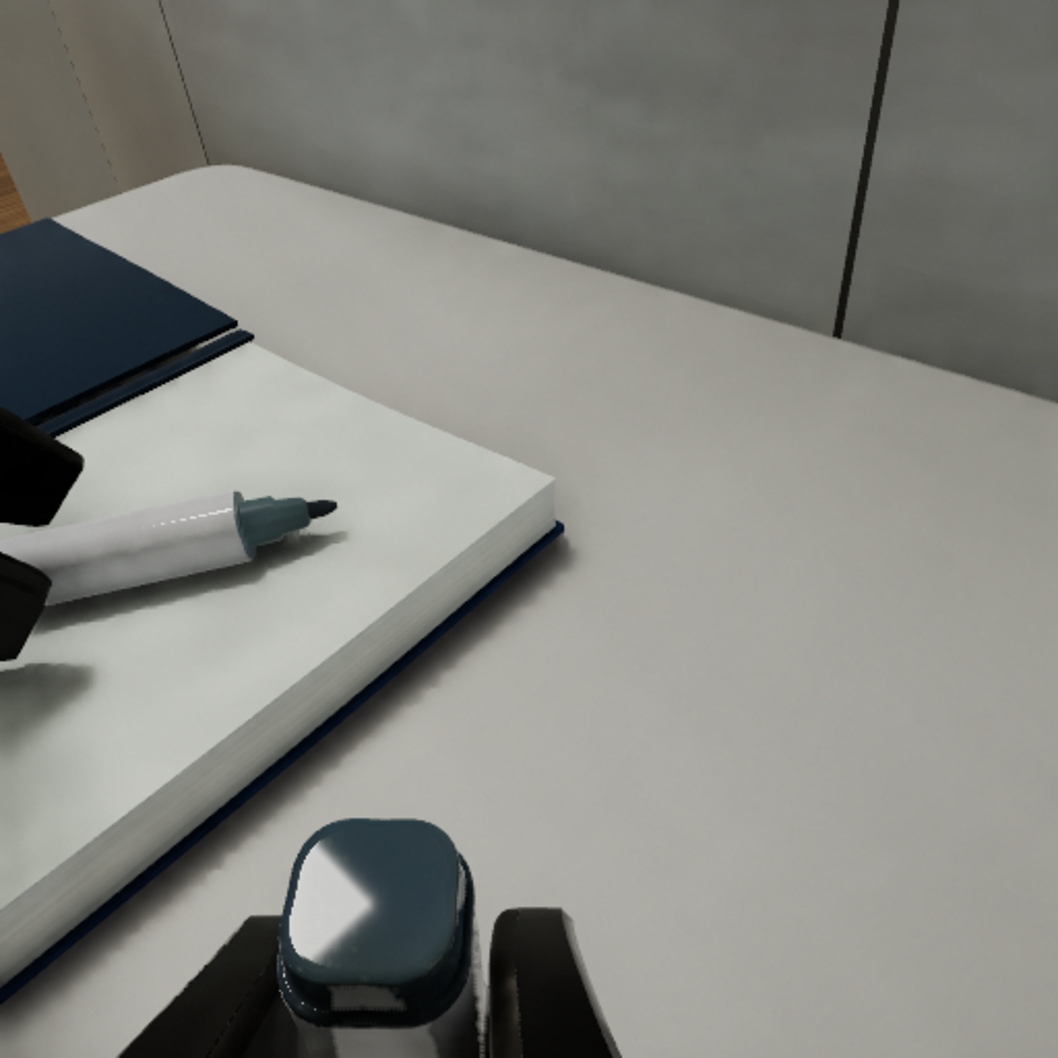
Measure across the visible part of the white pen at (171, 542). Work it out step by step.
Actual span ≈ 1.7 cm
Edge pixels: (163, 504), (179, 576)
Span in pixels = √((179 - 163)² + (576 - 504)²) = 74 px
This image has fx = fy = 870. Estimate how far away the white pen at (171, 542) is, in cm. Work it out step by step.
Distance = focal length × actual span / span in pixels = 870 × 1.7 / 74 = 20.0 cm
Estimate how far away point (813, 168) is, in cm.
28.3
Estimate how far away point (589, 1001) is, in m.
0.062
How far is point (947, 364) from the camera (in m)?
0.289
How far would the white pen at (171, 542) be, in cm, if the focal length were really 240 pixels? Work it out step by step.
Distance = focal length × actual span / span in pixels = 240 × 1.7 / 74 = 5.5 cm
